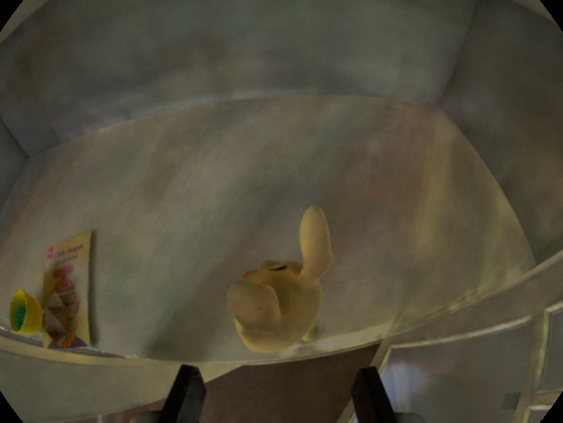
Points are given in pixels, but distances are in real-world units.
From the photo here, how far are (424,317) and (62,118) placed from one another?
69.4 cm

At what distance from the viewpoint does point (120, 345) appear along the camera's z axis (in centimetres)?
16.3

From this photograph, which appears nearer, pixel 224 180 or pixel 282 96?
pixel 224 180

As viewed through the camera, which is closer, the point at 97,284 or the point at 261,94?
the point at 97,284

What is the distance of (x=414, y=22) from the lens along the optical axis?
0.26m

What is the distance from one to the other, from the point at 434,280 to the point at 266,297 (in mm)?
211

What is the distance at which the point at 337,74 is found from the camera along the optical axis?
0.35m

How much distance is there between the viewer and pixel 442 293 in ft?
0.64

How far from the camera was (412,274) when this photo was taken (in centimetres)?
20.8

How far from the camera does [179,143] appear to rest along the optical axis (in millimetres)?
314

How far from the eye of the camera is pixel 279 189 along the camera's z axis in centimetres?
26.5

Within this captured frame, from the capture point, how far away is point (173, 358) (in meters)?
0.16

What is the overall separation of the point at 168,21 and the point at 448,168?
489mm

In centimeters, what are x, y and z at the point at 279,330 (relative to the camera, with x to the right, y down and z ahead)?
(-0.1, 6.0, 10.4)

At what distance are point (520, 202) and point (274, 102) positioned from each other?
46.7 centimetres

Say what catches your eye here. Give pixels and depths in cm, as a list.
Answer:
- small brown faceted ornament (54,305): 15.6 cm
- colourful paper (72,291): 18.1 cm
- yellow bunny figurine (271,305): 8.6 cm

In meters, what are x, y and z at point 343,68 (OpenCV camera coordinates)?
(0.110, -0.254, 0.343)

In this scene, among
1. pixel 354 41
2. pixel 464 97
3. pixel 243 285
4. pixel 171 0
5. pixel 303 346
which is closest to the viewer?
pixel 243 285
